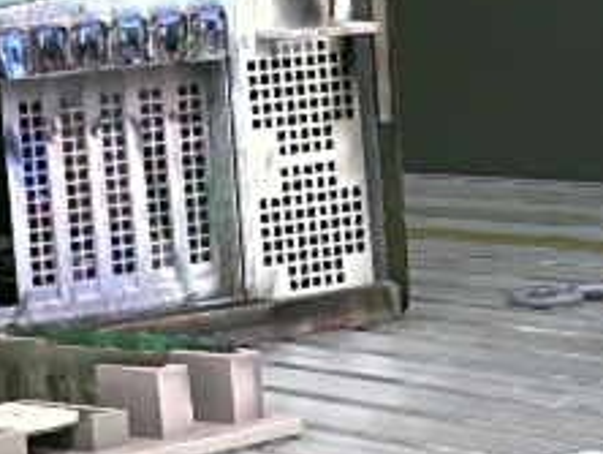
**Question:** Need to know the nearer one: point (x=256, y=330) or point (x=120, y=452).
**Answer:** point (x=120, y=452)

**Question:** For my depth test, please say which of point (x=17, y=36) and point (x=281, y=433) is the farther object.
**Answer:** point (x=17, y=36)

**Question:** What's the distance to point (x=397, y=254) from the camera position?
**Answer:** 1.43 metres

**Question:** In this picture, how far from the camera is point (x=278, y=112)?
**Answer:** 1.41 metres

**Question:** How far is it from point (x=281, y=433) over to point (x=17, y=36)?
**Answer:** 0.27 metres

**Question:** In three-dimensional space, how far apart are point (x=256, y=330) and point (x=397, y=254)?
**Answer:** 0.08 metres

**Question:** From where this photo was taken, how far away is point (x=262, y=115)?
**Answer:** 1.40 metres

